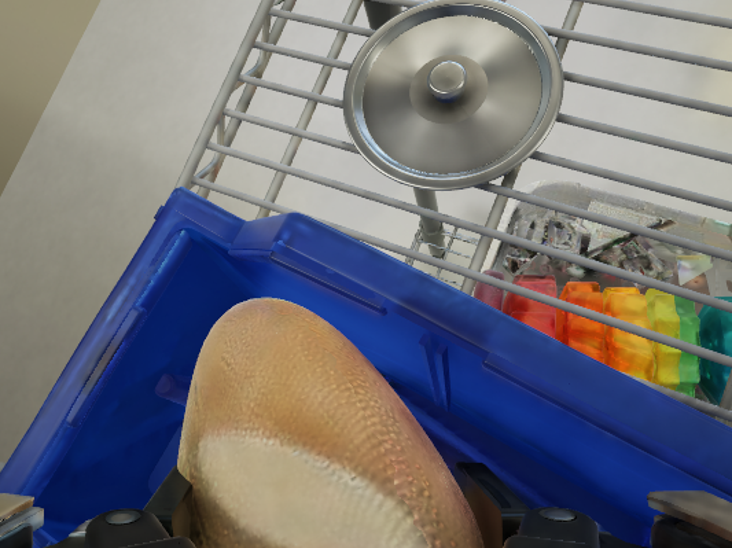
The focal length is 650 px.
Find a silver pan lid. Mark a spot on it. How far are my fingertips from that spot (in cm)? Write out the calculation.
Where the fingertips would meet: pixel (329, 499), depth ≈ 15.5 cm
Silver pan lid: pixel (475, 87), depth ≈ 29.2 cm
Ahead = object depth - fingertip depth = 29.2 - 15.5 = 13.7 cm
Right of the fingertips ≈ 7.1 cm
Down from the fingertips ≈ -13.9 cm
Total distance = √(ahead² + right² + down²) = √(13.7² + 7.1² + (-13.9)²) = 20.8 cm
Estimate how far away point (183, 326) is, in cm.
26.1
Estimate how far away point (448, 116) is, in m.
0.292
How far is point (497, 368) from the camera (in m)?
0.137
